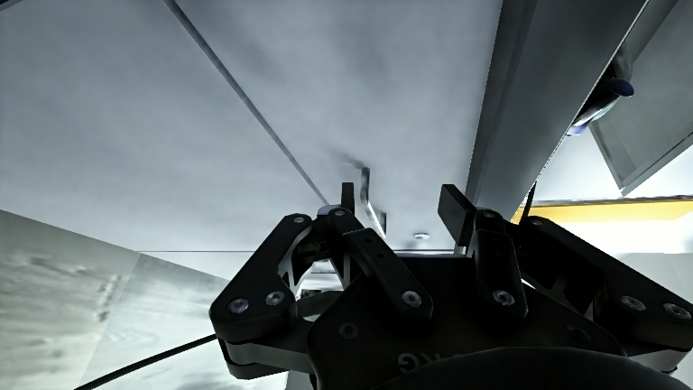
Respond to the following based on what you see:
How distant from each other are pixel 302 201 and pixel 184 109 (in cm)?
14.9

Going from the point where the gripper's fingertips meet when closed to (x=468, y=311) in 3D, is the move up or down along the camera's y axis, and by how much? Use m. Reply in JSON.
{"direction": "down", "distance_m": 0.035}

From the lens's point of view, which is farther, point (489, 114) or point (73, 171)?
point (73, 171)

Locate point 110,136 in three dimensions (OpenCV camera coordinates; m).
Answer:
(-0.203, -0.050, 0.221)

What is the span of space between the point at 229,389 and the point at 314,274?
2.427ft

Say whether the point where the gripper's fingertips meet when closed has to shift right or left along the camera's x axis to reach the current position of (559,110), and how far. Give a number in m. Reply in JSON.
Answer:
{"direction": "right", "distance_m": 0.086}

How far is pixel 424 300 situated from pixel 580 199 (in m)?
1.80

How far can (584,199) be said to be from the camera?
136.6 cm

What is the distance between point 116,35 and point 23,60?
0.08 m

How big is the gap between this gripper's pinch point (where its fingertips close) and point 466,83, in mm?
77

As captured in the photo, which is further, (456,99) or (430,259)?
(456,99)

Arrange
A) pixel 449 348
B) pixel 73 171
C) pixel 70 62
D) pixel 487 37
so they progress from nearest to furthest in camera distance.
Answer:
1. pixel 449 348
2. pixel 487 37
3. pixel 70 62
4. pixel 73 171

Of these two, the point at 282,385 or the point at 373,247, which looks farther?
the point at 282,385

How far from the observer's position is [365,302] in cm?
7.7

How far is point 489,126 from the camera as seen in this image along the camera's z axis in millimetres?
204

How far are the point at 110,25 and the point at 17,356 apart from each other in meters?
0.75

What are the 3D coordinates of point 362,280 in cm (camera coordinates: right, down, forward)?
(0.5, 2.8, 8.5)

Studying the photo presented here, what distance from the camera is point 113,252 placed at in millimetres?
660

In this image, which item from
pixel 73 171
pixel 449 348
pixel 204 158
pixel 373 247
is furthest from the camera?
pixel 73 171

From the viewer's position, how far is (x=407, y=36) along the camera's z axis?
129 mm

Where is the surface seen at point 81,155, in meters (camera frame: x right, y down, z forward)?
(-0.261, -0.039, 0.253)

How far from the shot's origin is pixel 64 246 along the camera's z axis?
22.53 inches

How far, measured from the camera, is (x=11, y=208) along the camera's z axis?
0.42m

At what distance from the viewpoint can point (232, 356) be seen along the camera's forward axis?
0.245ft

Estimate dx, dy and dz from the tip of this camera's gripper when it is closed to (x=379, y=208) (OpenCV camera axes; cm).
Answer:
(0.7, 1.7, 13.5)

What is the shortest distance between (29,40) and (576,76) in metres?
0.29

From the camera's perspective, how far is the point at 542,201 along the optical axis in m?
1.43
